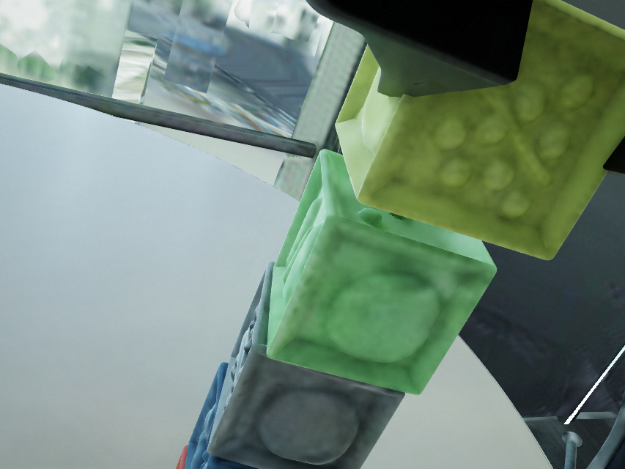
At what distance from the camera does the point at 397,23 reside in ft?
0.212

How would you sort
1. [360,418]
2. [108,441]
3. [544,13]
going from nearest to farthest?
[544,13]
[360,418]
[108,441]

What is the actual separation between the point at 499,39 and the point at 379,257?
4.15 inches

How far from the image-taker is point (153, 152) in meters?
0.664

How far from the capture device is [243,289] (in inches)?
19.63

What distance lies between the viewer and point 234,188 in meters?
0.660

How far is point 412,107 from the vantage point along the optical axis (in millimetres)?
122

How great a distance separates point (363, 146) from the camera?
0.492 ft

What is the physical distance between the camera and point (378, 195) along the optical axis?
13.2 centimetres

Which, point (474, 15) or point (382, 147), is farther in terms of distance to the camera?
point (382, 147)

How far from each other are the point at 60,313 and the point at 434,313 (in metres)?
0.306

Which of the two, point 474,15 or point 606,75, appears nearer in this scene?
point 474,15

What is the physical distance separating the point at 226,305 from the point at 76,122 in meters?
0.331

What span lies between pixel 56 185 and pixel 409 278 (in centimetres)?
45.1

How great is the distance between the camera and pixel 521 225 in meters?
0.141

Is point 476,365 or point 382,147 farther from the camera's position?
point 476,365

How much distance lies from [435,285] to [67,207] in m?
0.422

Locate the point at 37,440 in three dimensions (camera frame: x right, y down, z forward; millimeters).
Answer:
(-147, 110, 313)

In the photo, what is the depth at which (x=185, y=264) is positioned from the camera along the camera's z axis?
1.639 feet

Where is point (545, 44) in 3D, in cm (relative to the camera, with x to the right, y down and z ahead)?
(5.0, -4.1, 12.1)

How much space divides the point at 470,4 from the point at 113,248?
1.493 ft

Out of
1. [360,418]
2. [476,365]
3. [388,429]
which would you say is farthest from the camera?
[476,365]

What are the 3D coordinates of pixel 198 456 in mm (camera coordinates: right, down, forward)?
(-49, 95, 248)
